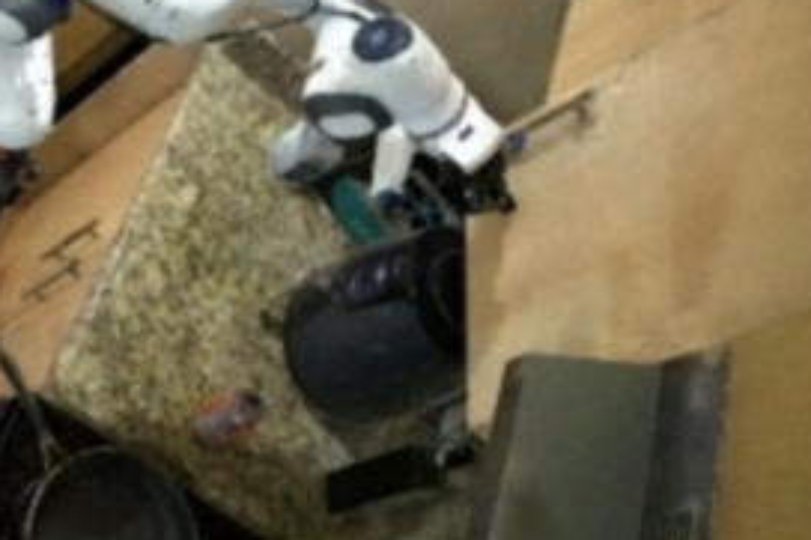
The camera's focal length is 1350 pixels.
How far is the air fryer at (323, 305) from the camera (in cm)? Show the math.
Real span ≈ 17.8 cm
Endpoints: (307, 268), (352, 369)
Span in pixels = √((352 - 307)² + (369 - 268)²) = 111 px
Distance from the camera = focal length · real span / span in pixels = 1350 · 17.8 / 111 = 216.5 cm
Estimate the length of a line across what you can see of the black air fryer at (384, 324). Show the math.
Real span ≈ 33.0 cm
Endpoints: (384, 238), (384, 426)
Span in pixels = 426 - 238 = 188 px
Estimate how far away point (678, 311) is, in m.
1.465
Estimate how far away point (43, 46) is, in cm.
181.0
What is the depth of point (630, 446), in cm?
137.4
